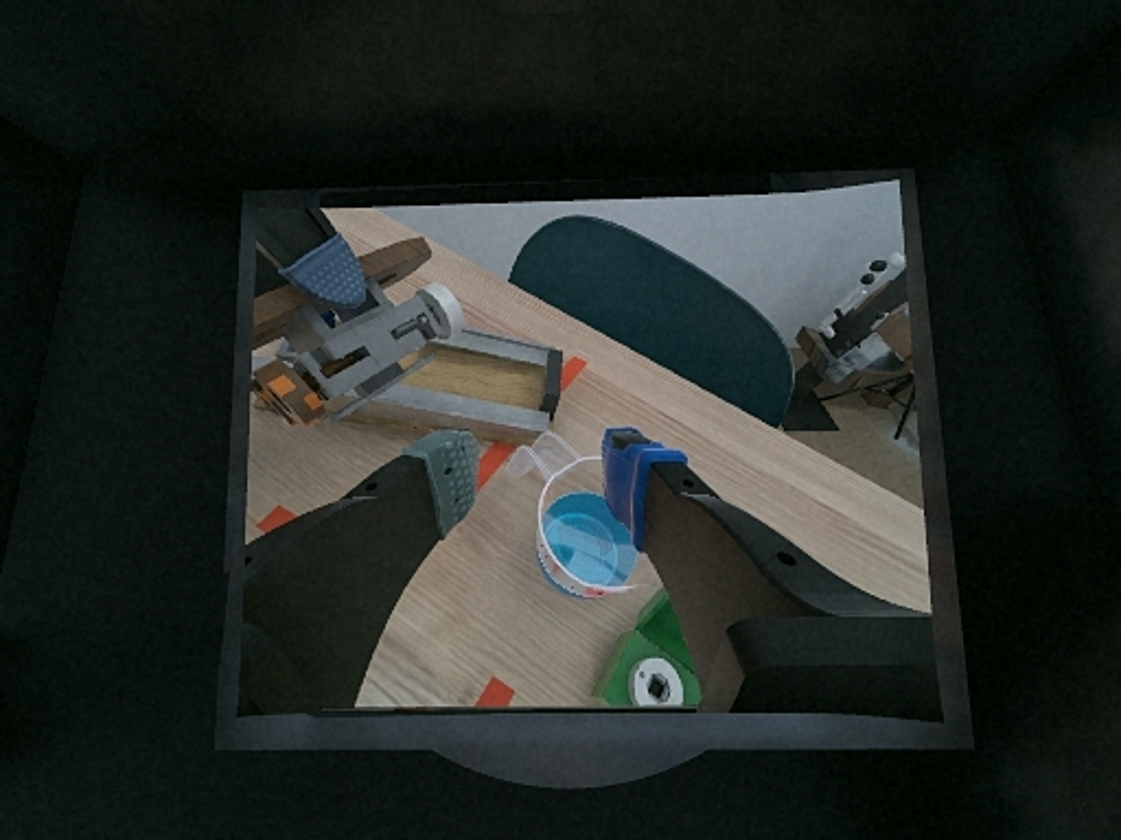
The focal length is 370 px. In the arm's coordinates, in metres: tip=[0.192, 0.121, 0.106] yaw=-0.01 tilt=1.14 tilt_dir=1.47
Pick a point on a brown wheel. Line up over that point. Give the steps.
Brown wheel: at (296, 386)
Spot straight below the gripper: (503, 576)
Gap right in the image ~ -0.105 m
Gap up in the image ~ 0.041 m
Image right, in the arm's axes = (cos(yaw), sin(yaw)) = (cos(-0.01), sin(-0.01)) = (1.000, -0.010)
Image up, in the arm's axes = (-sin(yaw), cos(yaw)) = (0.010, 1.000)
Move = gap right * image right + gap up * image up = -0.105 * (1.000, -0.010) + 0.041 * (0.010, 1.000) = (-0.105, 0.042) m
Goal = tip + move = (0.192, 0.121) + (-0.105, 0.042) = (0.087, 0.163) m
Distance to move = sqrt((-0.105)**2 + 0.042**2) = 0.113 m
Lined up before the move (within 0.02 m)? 0.113 >= 0.02, so no
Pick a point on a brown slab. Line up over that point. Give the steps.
Brown slab: at (377, 267)
Spot straight below the gripper: (503, 576)
Gap right in the image ~ -0.086 m
Gap up in the image ~ 0.109 m
Image right, in the arm's axes = (cos(yaw), sin(yaw)) = (cos(-0.01), sin(-0.01)) = (1.000, -0.010)
Image up, in the arm's axes = (-sin(yaw), cos(yaw)) = (0.010, 1.000)
Move = gap right * image right + gap up * image up = -0.086 * (1.000, -0.010) + 0.109 * (0.010, 1.000) = (-0.085, 0.110) m
Goal = tip + move = (0.192, 0.121) + (-0.085, 0.110) = (0.107, 0.231) m
Distance to move = sqrt((-0.085)**2 + 0.110**2) = 0.139 m
Lined up before the move (within 0.02 m)? 0.139 >= 0.02, so no
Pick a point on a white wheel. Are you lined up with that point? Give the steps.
White wheel: at (447, 309)
Spot straight below the gripper: (503, 576)
Gap right in the image ~ -0.051 m
Gap up in the image ~ 0.107 m
Image right, in the arm's axes = (cos(yaw), sin(yaw)) = (cos(-0.01), sin(-0.01)) = (1.000, -0.010)
Image up, in the arm's axes = (-sin(yaw), cos(yaw)) = (0.010, 1.000)
Move = gap right * image right + gap up * image up = -0.051 * (1.000, -0.010) + 0.107 * (0.010, 1.000) = (-0.050, 0.108) m
Goal = tip + move = (0.192, 0.121) + (-0.050, 0.108) = (0.142, 0.229) m
Distance to move = sqrt((-0.050)**2 + 0.108**2) = 0.119 m
Lined up (within 0.02 m)? 0.119 >= 0.02, so no
